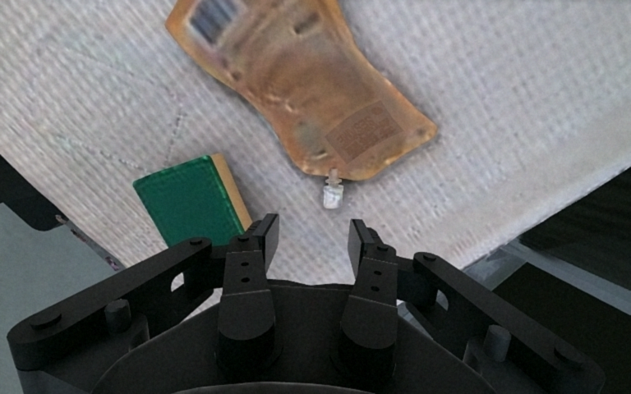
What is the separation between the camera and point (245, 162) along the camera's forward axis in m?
0.219

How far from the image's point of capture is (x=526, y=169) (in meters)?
0.222

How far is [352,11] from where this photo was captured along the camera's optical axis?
190 millimetres

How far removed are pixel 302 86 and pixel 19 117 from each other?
245 mm

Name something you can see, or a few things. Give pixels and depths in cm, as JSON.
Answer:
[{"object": "brown pouch", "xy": [329, 112], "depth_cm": 18.8}]

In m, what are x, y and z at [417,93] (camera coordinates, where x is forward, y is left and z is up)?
(0.205, -0.086, 0.086)

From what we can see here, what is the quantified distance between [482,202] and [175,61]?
0.295 m

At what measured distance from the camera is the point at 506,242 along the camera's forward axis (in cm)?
24.2

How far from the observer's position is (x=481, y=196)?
0.228m

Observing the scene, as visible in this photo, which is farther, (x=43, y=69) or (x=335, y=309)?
(x=43, y=69)

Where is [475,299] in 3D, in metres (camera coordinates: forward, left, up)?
(0.077, -0.050, -0.032)

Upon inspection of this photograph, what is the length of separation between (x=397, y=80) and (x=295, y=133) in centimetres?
9.5

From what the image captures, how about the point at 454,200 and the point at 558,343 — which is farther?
the point at 454,200

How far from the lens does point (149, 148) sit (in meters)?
0.216

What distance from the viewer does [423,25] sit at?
7.57 inches

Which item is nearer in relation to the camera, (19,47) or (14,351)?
(14,351)

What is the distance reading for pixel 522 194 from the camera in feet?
0.748

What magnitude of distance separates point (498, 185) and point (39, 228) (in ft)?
3.696
